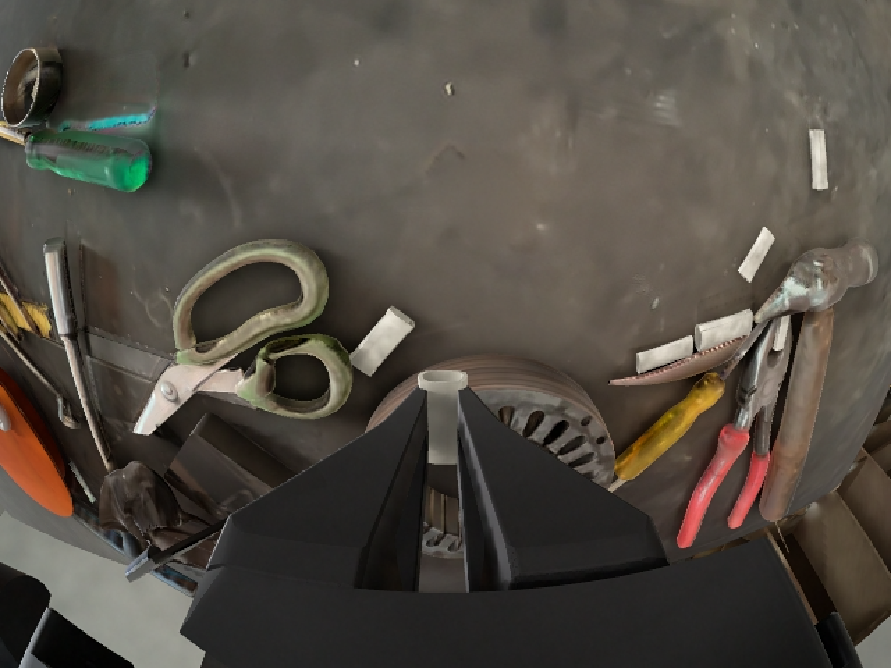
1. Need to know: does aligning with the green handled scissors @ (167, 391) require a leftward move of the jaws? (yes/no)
yes
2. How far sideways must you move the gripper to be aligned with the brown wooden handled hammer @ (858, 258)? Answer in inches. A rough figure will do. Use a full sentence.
Centering the tool tip on the brown wooden handled hammer @ (858, 258) calls for a sideways translation of 9 inches right.
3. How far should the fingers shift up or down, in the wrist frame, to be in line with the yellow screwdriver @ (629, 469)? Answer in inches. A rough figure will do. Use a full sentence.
In the gripper frame, the vertical correction needed to align with the yellow screwdriver @ (629, 469) is 3 inches down.
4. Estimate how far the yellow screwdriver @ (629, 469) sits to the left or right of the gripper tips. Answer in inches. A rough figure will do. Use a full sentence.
The off-center distance of the yellow screwdriver @ (629, 469) from the gripper centerline is 4 inches right.
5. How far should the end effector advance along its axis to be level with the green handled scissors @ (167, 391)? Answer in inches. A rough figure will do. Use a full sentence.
The forward offset of the green handled scissors @ (167, 391) from the gripper's fingertips along the gripper's axis is 2 inches.
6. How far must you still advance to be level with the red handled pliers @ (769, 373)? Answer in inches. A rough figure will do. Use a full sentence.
The forward offset of the red handled pliers @ (769, 373) from the gripper's fingertips along the gripper's axis is 2 inches.
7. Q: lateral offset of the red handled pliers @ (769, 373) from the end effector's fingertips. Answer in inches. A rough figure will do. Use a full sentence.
The lateral move that lines the hand up with the red handled pliers @ (769, 373) is 8 inches right.
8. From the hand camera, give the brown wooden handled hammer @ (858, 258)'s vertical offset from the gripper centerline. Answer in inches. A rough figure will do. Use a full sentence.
Measured in the wrist cam image, the brown wooden handled hammer @ (858, 258)'s vertical distance from the end effector's aim line is 2 inches up.
